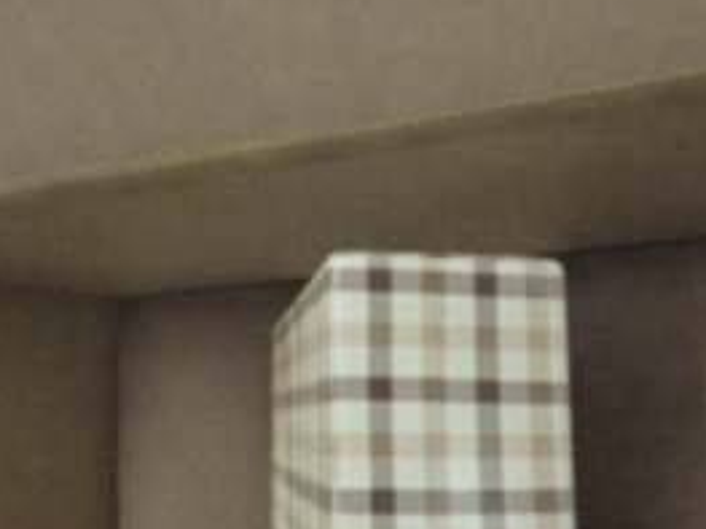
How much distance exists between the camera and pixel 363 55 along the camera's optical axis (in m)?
0.123

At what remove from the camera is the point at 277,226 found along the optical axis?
7.08 inches

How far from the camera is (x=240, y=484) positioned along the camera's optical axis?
0.800ft

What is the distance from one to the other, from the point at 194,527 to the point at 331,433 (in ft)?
0.441

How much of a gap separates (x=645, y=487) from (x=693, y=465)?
1.0 cm

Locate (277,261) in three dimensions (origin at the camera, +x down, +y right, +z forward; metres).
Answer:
(-0.001, -0.016, 0.218)

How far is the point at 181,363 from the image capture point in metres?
0.256

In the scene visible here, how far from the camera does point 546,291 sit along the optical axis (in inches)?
5.19

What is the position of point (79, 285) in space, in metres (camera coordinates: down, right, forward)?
(0.005, -0.066, 0.246)

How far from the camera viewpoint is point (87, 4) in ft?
0.435

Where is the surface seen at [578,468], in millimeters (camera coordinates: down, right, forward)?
(41, 46, 209)

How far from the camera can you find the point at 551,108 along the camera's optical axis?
11.9 cm

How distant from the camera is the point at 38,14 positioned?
0.136 metres

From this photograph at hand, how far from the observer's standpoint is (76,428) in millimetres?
251

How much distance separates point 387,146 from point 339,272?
0.057 ft
